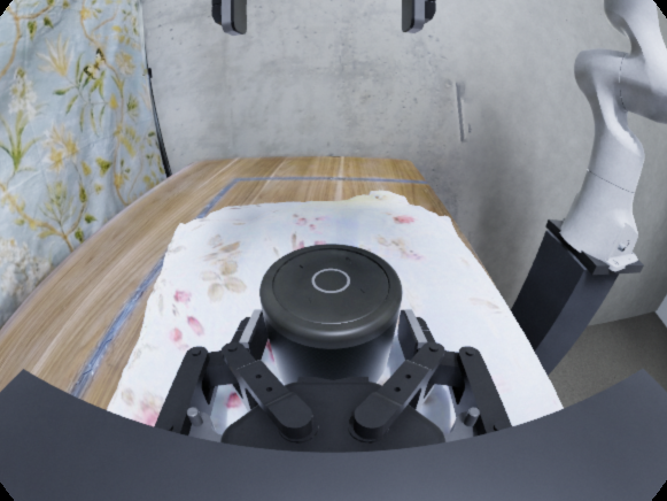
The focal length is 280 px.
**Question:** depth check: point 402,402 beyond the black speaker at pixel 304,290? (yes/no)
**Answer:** No

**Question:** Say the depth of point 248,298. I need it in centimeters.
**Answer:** Depth: 23.8 cm.

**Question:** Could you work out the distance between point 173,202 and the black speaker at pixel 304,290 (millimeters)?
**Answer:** 548 mm or so.

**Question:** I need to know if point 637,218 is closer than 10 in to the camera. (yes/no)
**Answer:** No

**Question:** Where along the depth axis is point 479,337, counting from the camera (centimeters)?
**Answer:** The camera is 18.1 cm from point 479,337.

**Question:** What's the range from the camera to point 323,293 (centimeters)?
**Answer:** Point 323,293 sits about 14.3 cm away.

